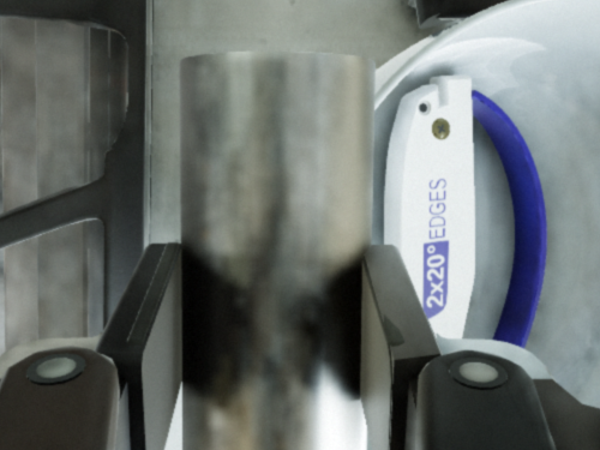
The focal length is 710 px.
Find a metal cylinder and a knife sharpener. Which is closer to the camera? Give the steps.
Metal cylinder: pixel (291, 162), depth ≈ 10.0 cm
Knife sharpener: pixel (415, 216), depth ≈ 24.4 cm
Comparison: 10.0 < 24.4
Answer: metal cylinder
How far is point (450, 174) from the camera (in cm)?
24.5
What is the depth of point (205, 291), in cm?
10.6
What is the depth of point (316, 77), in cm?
10.0
